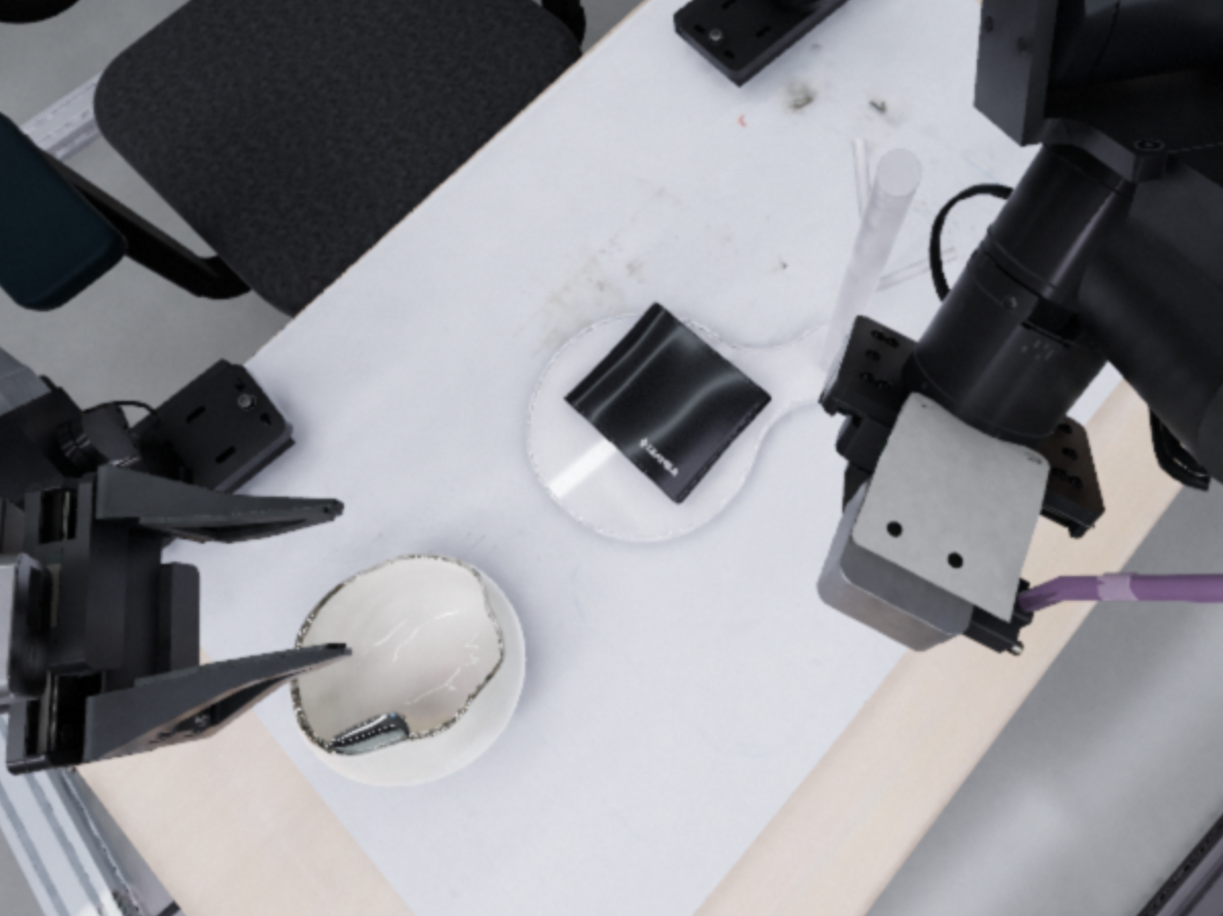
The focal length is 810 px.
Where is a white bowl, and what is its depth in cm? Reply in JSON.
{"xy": [436, 707], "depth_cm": 53.6}
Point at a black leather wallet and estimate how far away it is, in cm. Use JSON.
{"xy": [662, 397], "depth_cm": 57.0}
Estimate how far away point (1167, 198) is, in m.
0.199
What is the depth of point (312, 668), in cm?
31.4
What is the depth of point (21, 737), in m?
0.274
